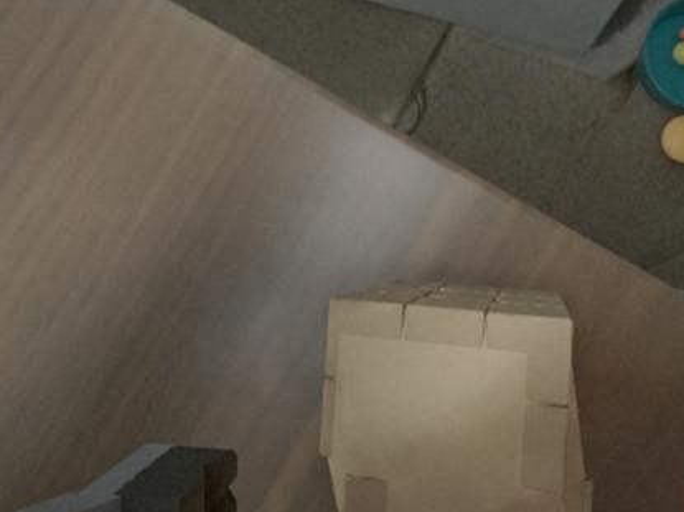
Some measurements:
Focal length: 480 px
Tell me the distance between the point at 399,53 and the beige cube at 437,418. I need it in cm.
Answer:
About 103.6 centimetres.
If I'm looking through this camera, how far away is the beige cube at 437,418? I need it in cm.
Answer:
About 10.3 centimetres.
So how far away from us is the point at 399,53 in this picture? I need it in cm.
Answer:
About 101.5 centimetres.
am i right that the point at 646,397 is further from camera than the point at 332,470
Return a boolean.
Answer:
True
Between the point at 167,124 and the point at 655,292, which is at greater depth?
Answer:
The point at 167,124.
